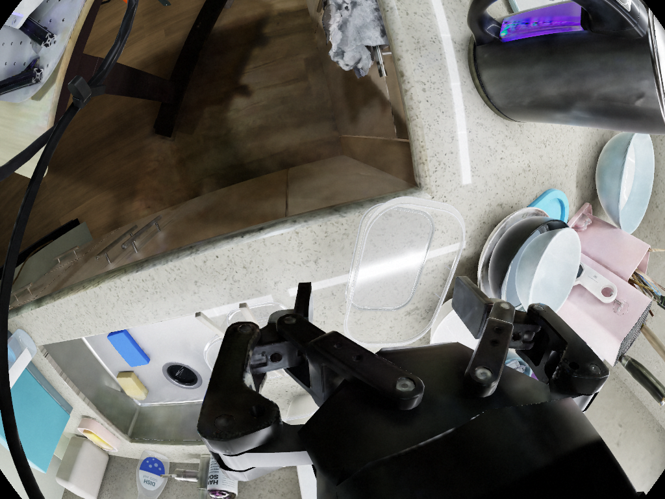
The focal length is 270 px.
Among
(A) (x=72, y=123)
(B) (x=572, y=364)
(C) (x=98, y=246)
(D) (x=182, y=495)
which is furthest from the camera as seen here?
(A) (x=72, y=123)

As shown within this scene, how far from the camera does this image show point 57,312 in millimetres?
318

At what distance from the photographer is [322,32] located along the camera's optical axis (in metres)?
0.692

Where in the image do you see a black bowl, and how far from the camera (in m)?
(514, 234), 0.321 m

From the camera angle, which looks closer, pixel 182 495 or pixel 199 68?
pixel 182 495

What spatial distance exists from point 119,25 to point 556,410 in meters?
1.607

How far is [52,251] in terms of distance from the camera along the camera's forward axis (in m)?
0.765

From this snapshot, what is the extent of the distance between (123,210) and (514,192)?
1.471 meters

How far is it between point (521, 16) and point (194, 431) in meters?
1.003

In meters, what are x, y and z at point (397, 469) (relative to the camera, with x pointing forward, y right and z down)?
(0.035, 0.011, 0.037)

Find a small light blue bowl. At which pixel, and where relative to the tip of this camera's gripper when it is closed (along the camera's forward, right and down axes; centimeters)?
(554, 279), offset (18.6, 34.3, 2.7)

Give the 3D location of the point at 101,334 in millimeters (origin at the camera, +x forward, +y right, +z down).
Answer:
(522, -612, 227)

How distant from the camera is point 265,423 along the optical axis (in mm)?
60

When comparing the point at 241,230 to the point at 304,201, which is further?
the point at 304,201

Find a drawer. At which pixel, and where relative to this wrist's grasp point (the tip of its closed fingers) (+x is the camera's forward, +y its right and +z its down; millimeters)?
(81, 253), offset (603, -1033, -8)

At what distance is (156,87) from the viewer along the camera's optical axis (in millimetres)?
647

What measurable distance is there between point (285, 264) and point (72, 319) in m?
0.427

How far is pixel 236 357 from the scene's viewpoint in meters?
0.086

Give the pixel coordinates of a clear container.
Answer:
[404, 303]

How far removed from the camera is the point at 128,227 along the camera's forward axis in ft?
2.971

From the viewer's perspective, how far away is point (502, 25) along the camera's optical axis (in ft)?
0.612
